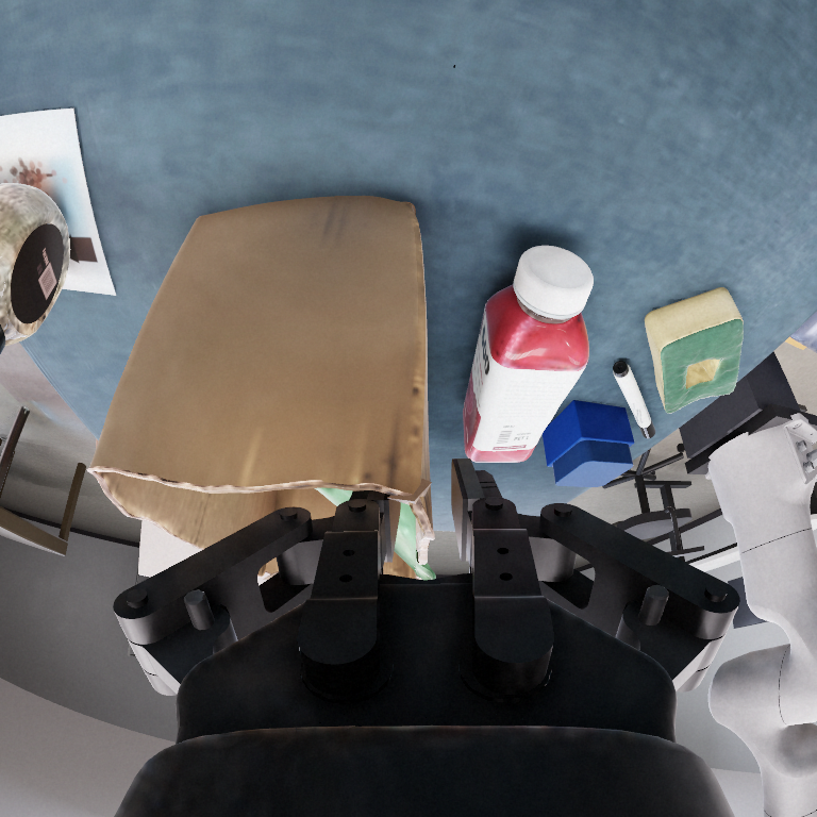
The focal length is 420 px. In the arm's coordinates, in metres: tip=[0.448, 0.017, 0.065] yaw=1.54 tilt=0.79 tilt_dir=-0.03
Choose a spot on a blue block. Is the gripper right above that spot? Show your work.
Blue block: pixel (596, 453)
Spot straight below the gripper: (422, 309)
Error right in the picture: about 0.151 m
Error up in the picture: about -0.174 m
Picture right, in the arm's axes = (cos(yaw), sin(yaw)) = (cos(1.54), sin(1.54)) = (0.031, 1.000)
Picture up, in the arm's axes = (-sin(yaw), cos(yaw)) = (-1.000, 0.031)
Move = error right * picture right + error up * picture up = 0.151 * (0.031, 1.000) + (-0.174) * (-1.000, 0.031) = (0.179, 0.146) m
Goal = tip + move = (0.448, 0.017) + (0.179, 0.146) = (0.627, 0.163) m
Distance to move = sqrt(0.179^2 + 0.146^2) = 0.231 m
Lined up (within 0.02 m)? 0.231 >= 0.02, so no
